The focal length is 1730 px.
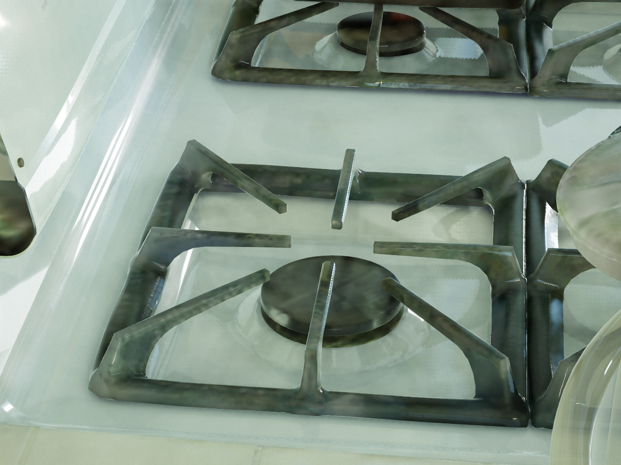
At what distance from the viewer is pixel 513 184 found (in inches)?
42.42

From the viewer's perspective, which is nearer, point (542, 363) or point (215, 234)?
point (542, 363)

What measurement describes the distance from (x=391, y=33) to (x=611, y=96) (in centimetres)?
20.1

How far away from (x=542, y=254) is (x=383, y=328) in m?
0.107

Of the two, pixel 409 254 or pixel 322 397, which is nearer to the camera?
pixel 322 397

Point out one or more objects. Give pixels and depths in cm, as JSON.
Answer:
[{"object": "burner grate", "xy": [500, 397], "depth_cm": 87.2}]

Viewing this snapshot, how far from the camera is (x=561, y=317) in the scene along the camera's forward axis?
3.138 feet

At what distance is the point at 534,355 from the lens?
912mm

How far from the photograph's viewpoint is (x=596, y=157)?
2.823 ft

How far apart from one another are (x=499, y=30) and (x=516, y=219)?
1.015 ft

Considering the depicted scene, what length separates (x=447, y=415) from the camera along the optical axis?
0.870m

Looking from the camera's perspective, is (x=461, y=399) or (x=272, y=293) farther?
(x=272, y=293)

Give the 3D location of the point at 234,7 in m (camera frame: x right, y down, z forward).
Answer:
(-0.059, -0.175, 1.340)

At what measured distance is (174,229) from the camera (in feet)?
3.241

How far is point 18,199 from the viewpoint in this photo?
0.857 metres

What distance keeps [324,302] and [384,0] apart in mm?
418

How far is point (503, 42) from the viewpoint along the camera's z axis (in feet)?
4.015

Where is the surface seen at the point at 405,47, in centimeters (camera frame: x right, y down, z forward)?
(7.3, -14.2, 132.4)
